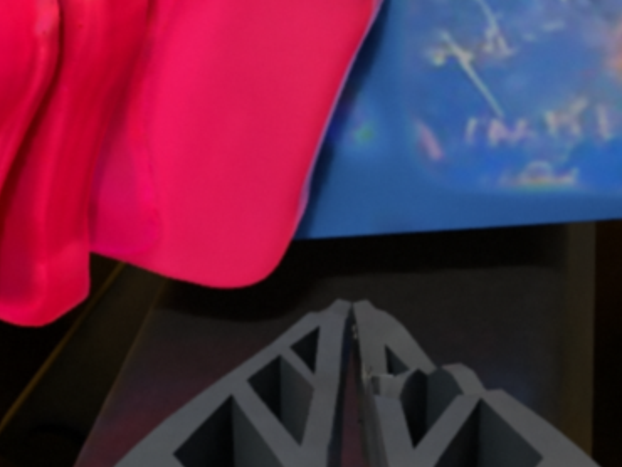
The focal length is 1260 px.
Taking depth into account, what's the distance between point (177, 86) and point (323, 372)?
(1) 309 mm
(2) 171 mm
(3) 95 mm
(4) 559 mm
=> (2)
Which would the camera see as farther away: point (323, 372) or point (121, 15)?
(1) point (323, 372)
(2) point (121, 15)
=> (2)
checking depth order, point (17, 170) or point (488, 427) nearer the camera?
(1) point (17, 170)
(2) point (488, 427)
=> (2)
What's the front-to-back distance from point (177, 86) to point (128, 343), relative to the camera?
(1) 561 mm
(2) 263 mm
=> (1)
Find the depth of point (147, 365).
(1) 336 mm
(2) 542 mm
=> (1)
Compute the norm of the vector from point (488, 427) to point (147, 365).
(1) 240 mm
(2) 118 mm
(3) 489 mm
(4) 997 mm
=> (1)
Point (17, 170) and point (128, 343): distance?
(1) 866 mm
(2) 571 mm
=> (2)
